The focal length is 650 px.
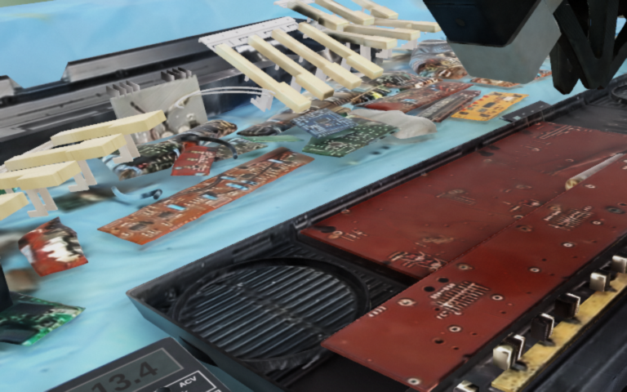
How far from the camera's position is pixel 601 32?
33.1cm

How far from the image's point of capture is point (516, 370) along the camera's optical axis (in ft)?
0.85

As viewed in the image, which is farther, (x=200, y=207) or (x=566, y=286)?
(x=200, y=207)

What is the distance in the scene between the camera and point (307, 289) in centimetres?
36.1

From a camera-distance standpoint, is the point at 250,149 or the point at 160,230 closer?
the point at 160,230

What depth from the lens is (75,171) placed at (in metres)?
0.43

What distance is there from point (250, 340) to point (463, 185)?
226 millimetres

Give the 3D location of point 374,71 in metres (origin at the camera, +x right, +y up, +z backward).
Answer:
(0.069, 0.140, -0.732)

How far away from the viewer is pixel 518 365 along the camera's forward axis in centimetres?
26.1

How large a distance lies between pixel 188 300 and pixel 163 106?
31.3 centimetres

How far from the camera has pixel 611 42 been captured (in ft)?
1.10

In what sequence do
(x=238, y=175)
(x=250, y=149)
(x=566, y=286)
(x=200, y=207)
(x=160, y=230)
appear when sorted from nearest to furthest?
(x=566, y=286) < (x=160, y=230) < (x=200, y=207) < (x=238, y=175) < (x=250, y=149)

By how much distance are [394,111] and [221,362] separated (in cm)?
40.0

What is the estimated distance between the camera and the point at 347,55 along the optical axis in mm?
747

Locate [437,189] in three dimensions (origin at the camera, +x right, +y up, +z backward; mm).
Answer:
(90, 4, -472)

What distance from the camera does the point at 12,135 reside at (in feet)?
2.35

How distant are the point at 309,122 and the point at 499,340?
0.35 meters

